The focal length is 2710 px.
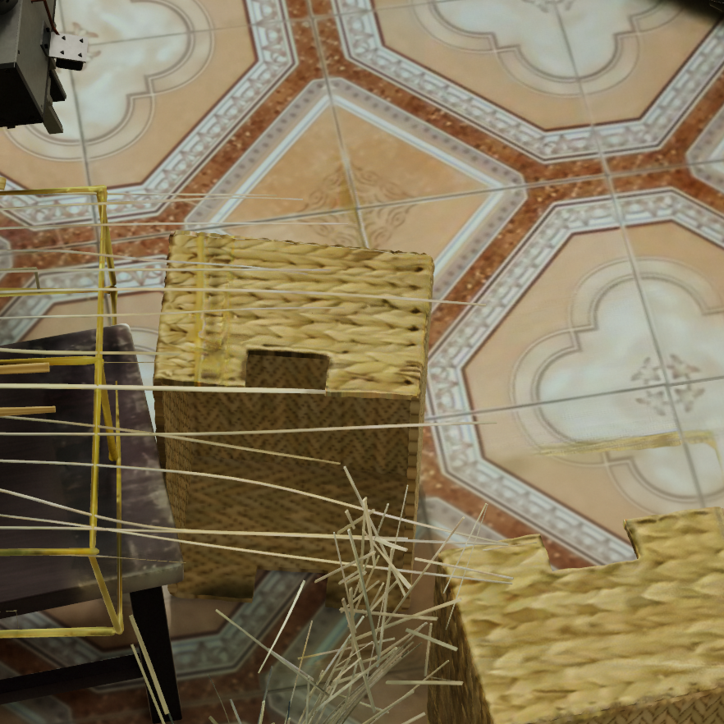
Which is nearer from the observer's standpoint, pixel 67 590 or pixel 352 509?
pixel 67 590

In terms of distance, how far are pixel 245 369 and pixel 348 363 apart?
9.7cm

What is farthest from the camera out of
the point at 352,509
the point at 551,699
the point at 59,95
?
the point at 352,509

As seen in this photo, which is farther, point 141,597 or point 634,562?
point 141,597

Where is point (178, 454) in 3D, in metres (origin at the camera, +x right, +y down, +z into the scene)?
(-0.188, 0.095, 2.785)

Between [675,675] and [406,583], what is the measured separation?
0.32 metres

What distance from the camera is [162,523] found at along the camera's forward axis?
253.6cm

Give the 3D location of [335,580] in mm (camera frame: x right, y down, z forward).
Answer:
(-28, 232, 2869)

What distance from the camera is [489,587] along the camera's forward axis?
241.0 cm

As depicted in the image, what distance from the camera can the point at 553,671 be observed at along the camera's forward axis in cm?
236.5

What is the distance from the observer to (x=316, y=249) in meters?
2.61

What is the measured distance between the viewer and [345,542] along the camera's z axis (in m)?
2.90

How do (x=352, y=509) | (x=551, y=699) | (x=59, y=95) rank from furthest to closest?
(x=352, y=509) > (x=59, y=95) > (x=551, y=699)

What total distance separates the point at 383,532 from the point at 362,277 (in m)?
0.40

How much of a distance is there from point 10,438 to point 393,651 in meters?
0.53

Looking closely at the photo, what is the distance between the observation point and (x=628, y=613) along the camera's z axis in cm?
239.6

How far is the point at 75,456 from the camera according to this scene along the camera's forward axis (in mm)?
2576

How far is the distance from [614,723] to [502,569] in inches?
6.72

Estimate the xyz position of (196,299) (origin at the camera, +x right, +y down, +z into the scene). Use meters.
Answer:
(-0.157, -0.060, 2.583)

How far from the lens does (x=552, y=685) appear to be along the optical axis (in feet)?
7.74

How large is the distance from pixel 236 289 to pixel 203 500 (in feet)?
1.61

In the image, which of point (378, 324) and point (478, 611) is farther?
point (378, 324)

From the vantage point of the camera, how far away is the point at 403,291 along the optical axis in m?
2.59
